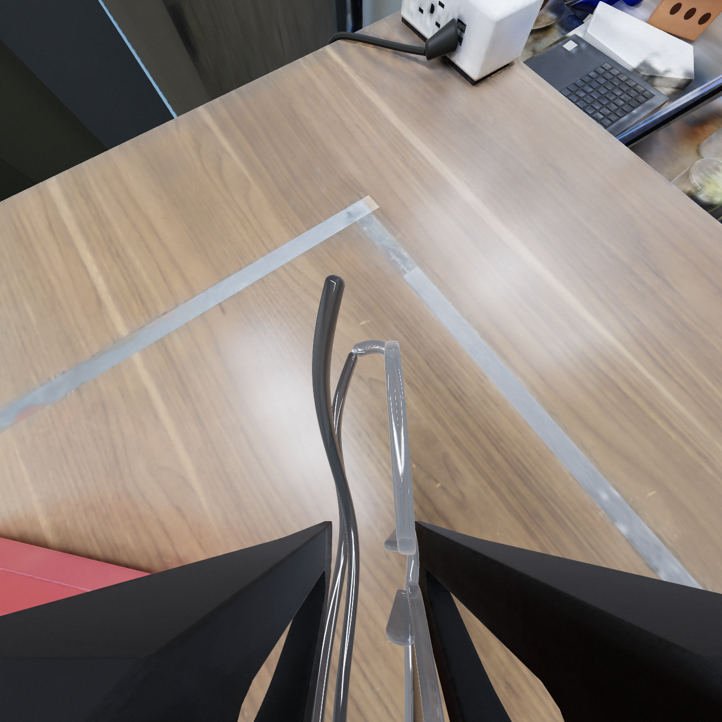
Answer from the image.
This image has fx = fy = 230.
**I need the actual distance from the surface at <271, 608> to the glasses at <419, 652>, not the on-screen one. I need it in cm.**
4.7 cm

**How far off is the glasses at <419, 652> from whoever took this picture, in cm?**
5.3 cm

**depth from camera for the surface at <465, 405>
I need it in cm.**
19.0 cm

**I need to know which of the surface at <387, 243> and the surface at <704, 157> is farther from the camera.**
the surface at <704, 157>

**For this image, determine the depth of the surface at <155, 291>. I need it in cm.**
21.5 cm

